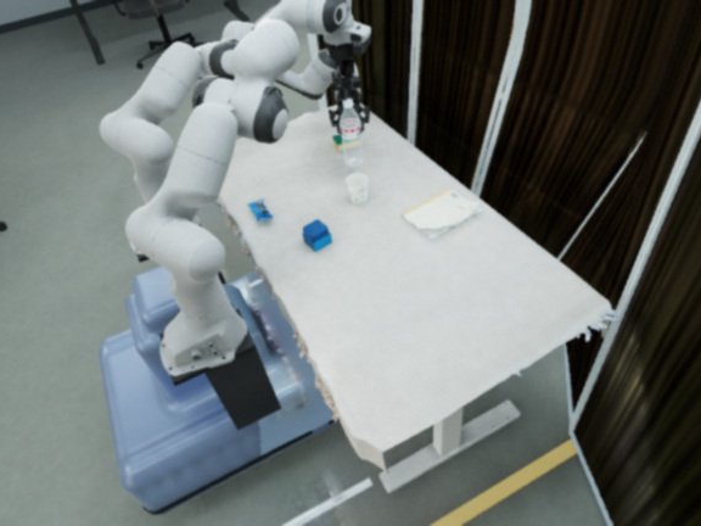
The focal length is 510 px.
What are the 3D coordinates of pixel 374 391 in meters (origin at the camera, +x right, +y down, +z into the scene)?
(0.055, 0.295, 1.163)

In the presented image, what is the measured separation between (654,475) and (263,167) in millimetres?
1511

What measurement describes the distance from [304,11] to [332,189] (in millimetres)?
585

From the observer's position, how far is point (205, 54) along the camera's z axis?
1435mm

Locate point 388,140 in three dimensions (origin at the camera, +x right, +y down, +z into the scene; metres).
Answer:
(0.143, -0.456, 1.888)

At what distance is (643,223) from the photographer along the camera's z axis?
1.15m

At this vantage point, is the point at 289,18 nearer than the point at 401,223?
Yes

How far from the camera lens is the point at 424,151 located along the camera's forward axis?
2306 millimetres

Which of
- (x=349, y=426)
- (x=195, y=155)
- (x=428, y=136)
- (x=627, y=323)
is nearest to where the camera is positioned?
(x=195, y=155)

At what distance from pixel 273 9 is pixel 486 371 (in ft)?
3.38

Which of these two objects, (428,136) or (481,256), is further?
(428,136)

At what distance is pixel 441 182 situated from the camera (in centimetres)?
167.8

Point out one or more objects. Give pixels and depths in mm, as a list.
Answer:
- clear plastic bottle (349, 139): 1622 mm
- white notebook (438, 216): 1546 mm

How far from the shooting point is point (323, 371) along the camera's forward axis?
1.22 m

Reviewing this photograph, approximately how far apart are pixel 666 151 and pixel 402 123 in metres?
1.39

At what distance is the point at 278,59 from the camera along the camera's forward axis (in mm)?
1090

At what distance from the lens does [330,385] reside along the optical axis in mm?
1189

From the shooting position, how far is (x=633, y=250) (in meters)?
1.21
